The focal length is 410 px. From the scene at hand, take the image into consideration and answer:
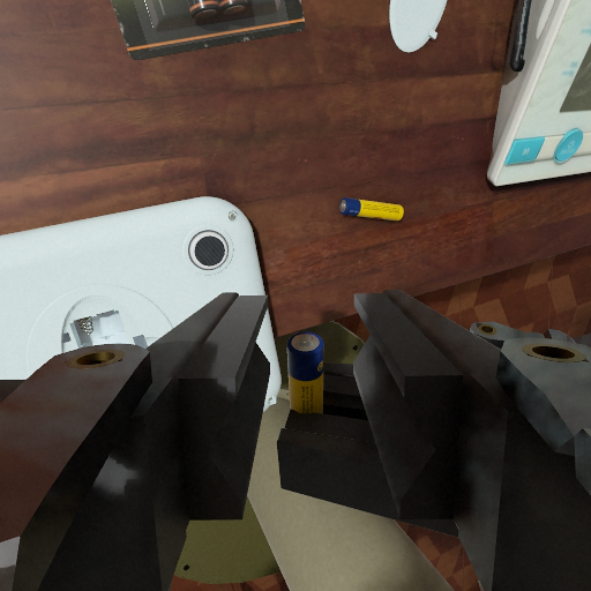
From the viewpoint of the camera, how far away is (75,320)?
0.657 ft

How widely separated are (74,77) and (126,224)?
0.224 feet

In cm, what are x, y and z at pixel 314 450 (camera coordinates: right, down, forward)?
(0.5, 4.2, 11.1)

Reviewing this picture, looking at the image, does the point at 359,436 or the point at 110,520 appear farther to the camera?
the point at 359,436

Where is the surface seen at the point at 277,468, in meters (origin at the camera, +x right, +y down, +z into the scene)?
(-0.026, 0.250, 0.599)

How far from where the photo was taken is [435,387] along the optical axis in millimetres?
54

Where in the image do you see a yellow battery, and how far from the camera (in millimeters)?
(312, 368), 113 millimeters

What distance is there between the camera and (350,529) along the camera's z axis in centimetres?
47.6

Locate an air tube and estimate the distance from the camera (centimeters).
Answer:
(521,39), 25.0 centimeters

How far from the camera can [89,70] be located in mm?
189

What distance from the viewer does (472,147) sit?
28.8cm

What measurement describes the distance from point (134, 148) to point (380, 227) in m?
0.155

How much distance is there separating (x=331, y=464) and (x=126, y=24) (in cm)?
20.7

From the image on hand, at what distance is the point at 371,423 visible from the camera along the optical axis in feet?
0.270

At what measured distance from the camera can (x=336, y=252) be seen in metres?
0.264

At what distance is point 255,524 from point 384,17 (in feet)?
2.882

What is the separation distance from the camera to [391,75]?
0.250 m

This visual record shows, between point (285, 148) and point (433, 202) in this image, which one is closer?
point (285, 148)

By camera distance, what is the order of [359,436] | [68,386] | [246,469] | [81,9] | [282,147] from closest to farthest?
1. [68,386]
2. [246,469]
3. [359,436]
4. [81,9]
5. [282,147]
